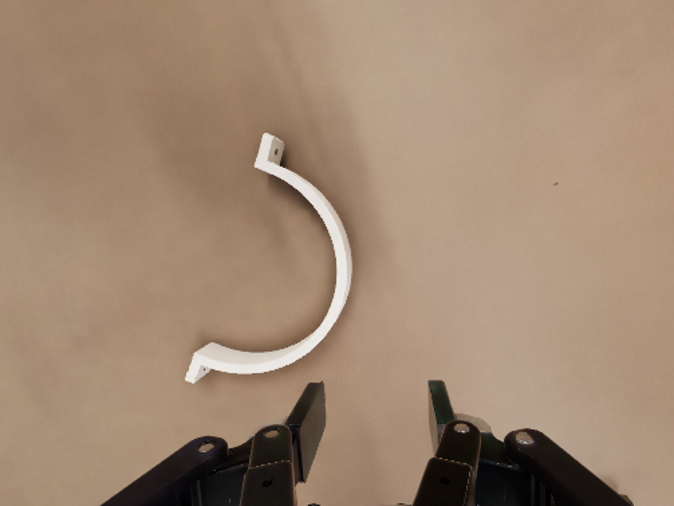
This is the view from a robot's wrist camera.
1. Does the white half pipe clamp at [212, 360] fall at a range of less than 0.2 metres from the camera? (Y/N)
N
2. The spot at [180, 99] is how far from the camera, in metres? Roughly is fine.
0.29 metres
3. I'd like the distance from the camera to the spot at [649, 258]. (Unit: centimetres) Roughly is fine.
22 centimetres
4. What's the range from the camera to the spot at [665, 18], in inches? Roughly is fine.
8 inches
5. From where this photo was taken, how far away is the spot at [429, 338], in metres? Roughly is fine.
0.26 metres
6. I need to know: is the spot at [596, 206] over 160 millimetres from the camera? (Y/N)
Y
